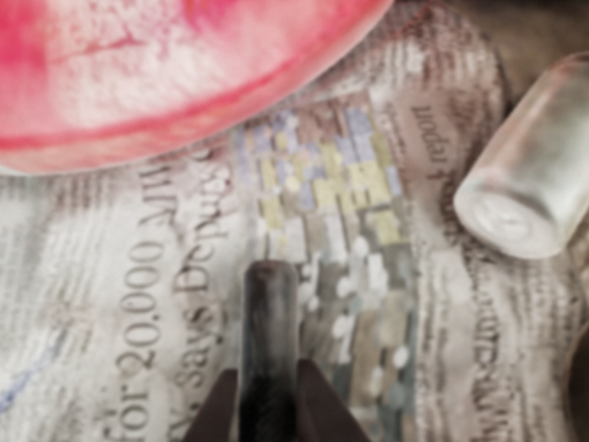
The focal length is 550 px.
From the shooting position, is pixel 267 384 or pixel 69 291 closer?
pixel 267 384

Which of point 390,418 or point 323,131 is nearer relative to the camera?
point 390,418

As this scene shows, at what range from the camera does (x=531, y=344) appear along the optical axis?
14.3 centimetres

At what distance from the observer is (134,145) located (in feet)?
0.443

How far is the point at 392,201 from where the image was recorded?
15.2cm

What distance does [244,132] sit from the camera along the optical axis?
15.4 cm

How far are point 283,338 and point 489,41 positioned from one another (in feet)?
0.380

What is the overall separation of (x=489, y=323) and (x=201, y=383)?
73mm

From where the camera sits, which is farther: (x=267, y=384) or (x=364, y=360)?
(x=364, y=360)

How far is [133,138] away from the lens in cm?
13.2

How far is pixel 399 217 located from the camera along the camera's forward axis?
0.493 feet

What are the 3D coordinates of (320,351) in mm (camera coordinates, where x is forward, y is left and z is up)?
(138, -6, -31)

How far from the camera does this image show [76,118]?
124mm

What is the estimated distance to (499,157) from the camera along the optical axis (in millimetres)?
132

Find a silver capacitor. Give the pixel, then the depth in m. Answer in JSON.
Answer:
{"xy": [584, 99], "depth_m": 0.134}

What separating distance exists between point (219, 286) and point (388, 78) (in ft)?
0.261

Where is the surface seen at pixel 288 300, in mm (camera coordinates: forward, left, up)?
(119, 2, -17)

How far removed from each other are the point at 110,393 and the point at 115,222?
0.139ft
